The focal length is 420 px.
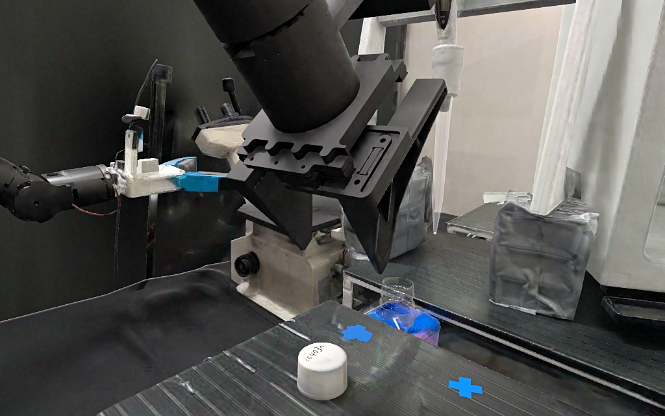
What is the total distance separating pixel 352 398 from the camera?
32.2 centimetres

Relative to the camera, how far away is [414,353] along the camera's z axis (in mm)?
381

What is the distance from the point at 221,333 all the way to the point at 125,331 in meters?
0.156

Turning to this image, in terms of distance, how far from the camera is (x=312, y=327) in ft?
1.377

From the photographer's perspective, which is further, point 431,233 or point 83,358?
point 431,233

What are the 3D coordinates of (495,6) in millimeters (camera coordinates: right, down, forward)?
(189, -233, 484)

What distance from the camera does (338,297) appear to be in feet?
2.398

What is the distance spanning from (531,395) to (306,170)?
264 millimetres

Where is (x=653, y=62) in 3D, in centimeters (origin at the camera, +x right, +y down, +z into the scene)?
(28.9, -13.1, 37.8)

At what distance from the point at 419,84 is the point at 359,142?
5.7cm

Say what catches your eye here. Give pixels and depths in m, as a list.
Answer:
- white bottle cap (316, 382): 0.317 m

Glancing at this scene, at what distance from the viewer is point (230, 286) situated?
84.9 cm

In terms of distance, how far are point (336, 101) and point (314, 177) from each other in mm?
41

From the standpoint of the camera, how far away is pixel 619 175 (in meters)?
0.418

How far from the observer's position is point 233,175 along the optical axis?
273 mm

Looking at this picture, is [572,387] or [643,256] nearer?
[643,256]

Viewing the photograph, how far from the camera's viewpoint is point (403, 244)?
613 millimetres

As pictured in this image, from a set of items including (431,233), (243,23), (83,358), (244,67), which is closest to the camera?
(243,23)
